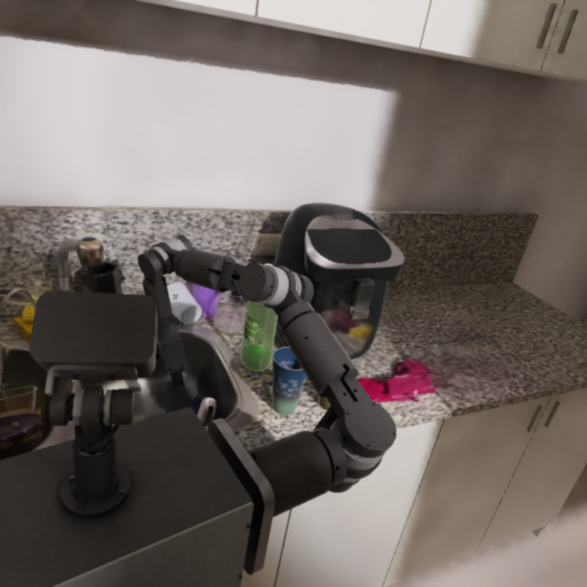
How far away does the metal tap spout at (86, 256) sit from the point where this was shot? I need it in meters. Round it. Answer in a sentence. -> It's about 1.1 metres away.
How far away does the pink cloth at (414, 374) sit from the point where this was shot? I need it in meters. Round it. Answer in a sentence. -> It's about 1.3 metres away.
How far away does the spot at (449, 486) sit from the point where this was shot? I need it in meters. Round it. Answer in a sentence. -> It's about 1.5 metres away.
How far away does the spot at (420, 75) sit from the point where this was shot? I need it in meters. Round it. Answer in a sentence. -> It's about 1.5 metres away.
